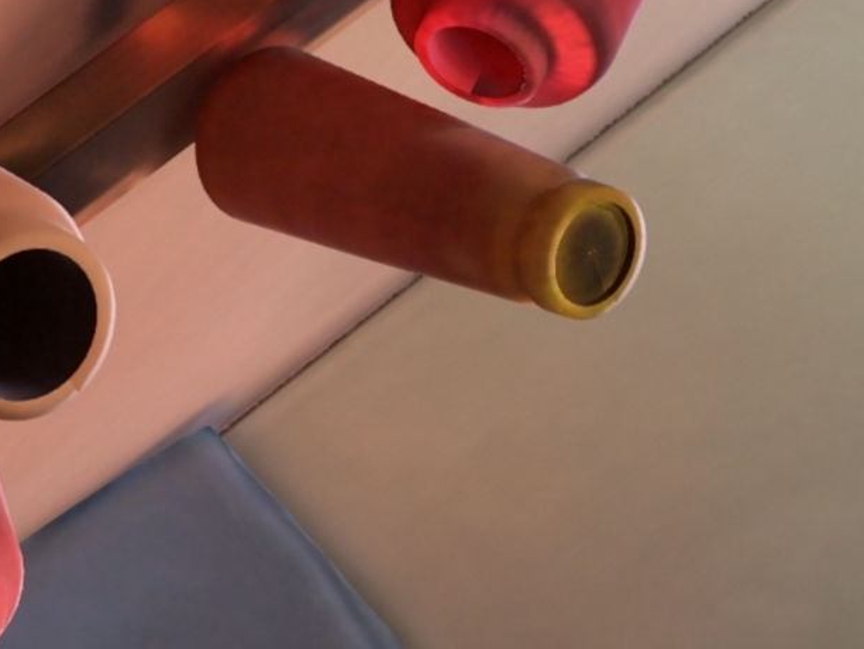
### Looking at the picture, what's the actual width of the small red thread cone @ (310, 171) in cm? Roughly is fine. Answer in JSON.
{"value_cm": 3}

### how far away is the small red thread cone @ (310, 171) from the camera in this shot
Measure in cm. Roughly is fine. Answer in JSON.
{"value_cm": 49}

